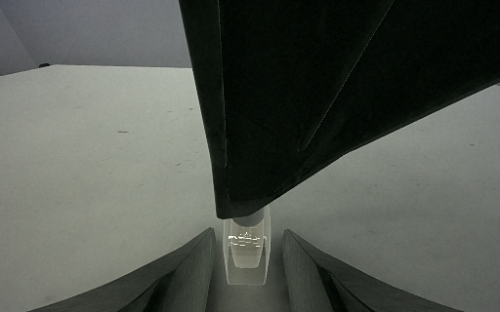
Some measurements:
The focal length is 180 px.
- the surface at column 106, row 179 lateral side vs the fingertips: left
- measured fingertip distance to the surface at column 138, row 155: 136 mm
- the surface at column 414, row 223 horizontal side vs hand: right
